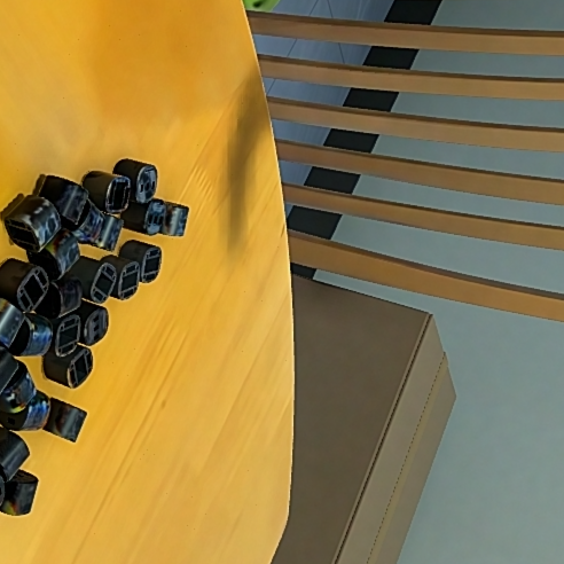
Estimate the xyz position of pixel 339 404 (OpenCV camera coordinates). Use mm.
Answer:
(95, 204, 1648)

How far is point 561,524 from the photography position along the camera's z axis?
1965 mm

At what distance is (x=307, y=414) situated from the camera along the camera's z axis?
65.12 inches

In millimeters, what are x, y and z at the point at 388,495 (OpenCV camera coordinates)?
(181, 370, 1718)

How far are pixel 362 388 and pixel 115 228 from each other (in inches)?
52.07

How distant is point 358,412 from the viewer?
5.363 ft

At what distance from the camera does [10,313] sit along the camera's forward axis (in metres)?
0.316

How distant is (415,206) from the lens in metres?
1.058

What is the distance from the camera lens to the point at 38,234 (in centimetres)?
31.8

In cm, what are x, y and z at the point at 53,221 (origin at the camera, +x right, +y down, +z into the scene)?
(-7.9, -2.1, 32.3)

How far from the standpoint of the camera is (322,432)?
1634 millimetres

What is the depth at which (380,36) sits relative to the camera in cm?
98.4

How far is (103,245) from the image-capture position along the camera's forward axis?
1.165 feet

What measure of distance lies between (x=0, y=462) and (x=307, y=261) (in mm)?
799
